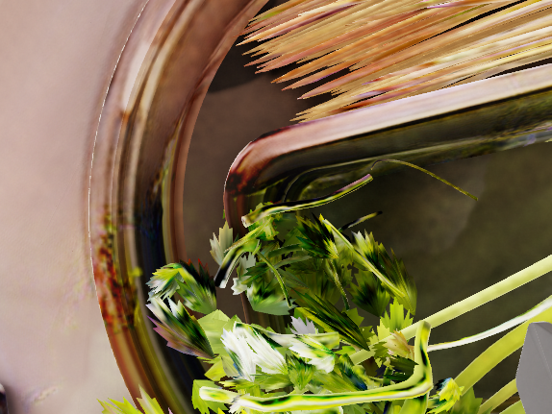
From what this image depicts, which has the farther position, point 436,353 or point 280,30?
point 436,353

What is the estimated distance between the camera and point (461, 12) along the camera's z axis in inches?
11.89

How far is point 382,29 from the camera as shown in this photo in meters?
0.327

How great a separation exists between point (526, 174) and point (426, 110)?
0.074 m

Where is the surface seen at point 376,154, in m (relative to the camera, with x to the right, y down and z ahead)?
(0.051, -0.028, 0.329)

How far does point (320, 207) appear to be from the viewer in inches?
14.21

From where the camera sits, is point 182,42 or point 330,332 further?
point 182,42

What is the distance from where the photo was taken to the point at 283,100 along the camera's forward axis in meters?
0.366

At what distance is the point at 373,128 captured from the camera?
0.304 m

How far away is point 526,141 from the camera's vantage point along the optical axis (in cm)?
33.2

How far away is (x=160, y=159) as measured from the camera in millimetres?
355

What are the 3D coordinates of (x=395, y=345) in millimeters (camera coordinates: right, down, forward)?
(51, 59, 283)

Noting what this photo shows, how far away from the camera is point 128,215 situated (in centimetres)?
33.7

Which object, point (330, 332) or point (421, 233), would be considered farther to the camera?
point (421, 233)

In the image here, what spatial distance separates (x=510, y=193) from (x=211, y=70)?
0.179 metres

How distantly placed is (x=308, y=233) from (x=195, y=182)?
9.9 centimetres

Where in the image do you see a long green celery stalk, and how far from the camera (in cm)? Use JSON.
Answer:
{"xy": [456, 307], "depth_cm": 29.1}

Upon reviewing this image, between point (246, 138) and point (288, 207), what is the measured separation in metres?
0.077
